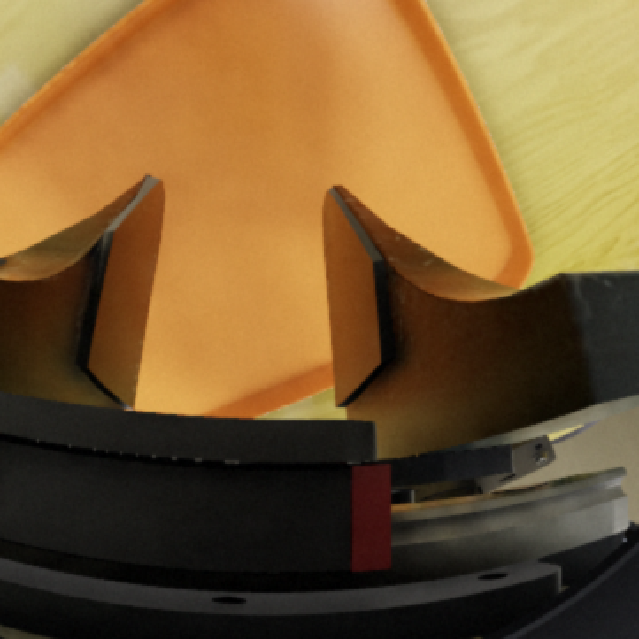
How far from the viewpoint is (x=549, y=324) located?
4.4cm

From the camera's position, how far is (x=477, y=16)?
6.43 inches

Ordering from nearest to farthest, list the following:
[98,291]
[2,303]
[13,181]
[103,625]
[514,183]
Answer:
1. [103,625]
2. [2,303]
3. [98,291]
4. [13,181]
5. [514,183]

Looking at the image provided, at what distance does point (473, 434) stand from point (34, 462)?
49 mm

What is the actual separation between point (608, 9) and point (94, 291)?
226 millimetres

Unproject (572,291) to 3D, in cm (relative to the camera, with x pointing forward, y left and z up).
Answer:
(4.1, -2.2, 0.1)

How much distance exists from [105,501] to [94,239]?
0.235 feet

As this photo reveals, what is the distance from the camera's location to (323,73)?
0.171 meters

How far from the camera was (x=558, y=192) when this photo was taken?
0.231 m

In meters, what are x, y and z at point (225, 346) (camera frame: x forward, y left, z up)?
(0.274, 0.051, -0.015)

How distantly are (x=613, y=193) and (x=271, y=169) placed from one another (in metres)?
0.187

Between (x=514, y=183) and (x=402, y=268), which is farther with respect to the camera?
(x=514, y=183)

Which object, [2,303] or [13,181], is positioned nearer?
[2,303]

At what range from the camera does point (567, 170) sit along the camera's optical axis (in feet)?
0.728

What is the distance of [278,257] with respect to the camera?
0.233 metres

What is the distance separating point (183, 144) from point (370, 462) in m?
0.179

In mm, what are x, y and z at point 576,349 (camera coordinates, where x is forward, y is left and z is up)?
(40, -22, -4)

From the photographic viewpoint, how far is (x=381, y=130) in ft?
0.629

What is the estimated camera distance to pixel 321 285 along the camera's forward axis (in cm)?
24.9

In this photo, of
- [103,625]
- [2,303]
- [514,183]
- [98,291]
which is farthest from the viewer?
[514,183]

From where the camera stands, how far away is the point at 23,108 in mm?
151

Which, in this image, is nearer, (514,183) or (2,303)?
(2,303)

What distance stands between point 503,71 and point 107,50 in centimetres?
16.0
